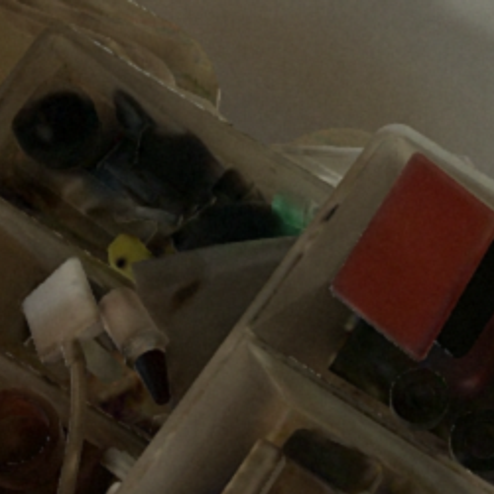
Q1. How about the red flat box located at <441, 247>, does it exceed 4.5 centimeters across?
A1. nope

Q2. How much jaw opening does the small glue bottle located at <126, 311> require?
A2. 1.2 centimeters

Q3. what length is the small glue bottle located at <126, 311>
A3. 3.2 centimeters

